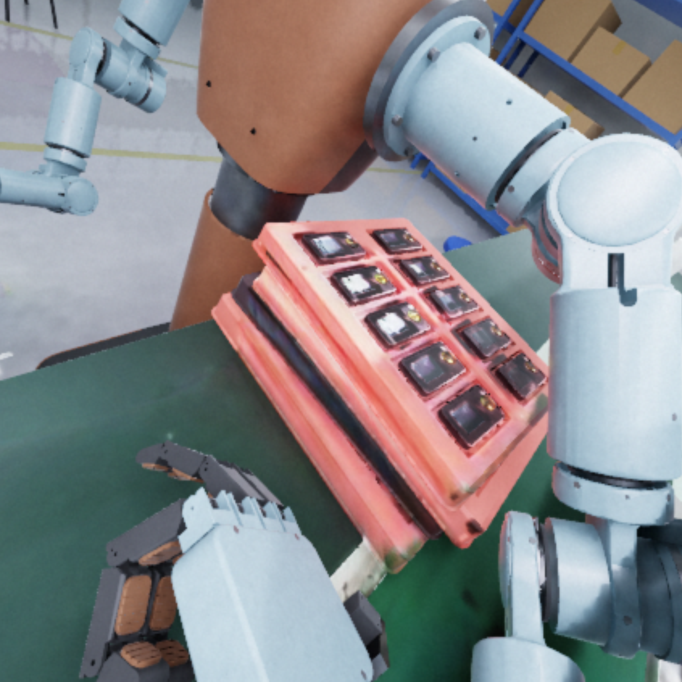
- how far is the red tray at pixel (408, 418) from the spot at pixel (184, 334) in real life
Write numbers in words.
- Thirty centimetres
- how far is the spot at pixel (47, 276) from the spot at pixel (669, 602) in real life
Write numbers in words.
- One hundred sixty-nine centimetres
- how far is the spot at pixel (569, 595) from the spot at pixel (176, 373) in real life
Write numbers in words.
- Forty-two centimetres
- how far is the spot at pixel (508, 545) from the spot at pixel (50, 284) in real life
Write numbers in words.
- One hundred fifty-seven centimetres
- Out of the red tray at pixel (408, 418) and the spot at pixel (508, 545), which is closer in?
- The spot at pixel (508, 545)
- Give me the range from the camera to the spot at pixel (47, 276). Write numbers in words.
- One hundred thirty-seven centimetres
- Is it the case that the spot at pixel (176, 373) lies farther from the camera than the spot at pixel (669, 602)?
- Yes
